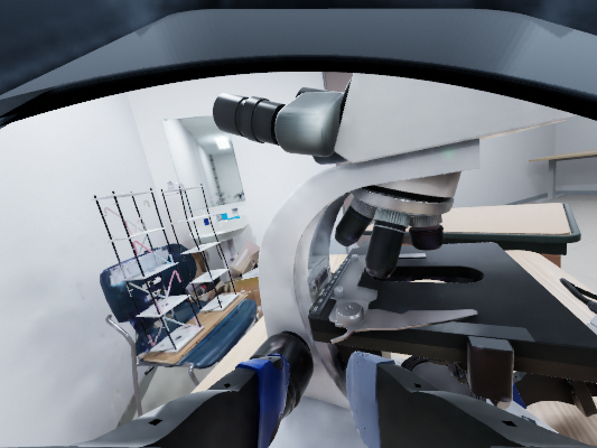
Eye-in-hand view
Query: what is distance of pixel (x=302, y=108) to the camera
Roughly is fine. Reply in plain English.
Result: Somewhere near 14 centimetres.
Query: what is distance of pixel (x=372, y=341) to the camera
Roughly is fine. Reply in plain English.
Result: Somewhere near 13 centimetres.
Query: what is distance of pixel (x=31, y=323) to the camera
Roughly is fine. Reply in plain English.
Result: Somewhere near 80 centimetres.
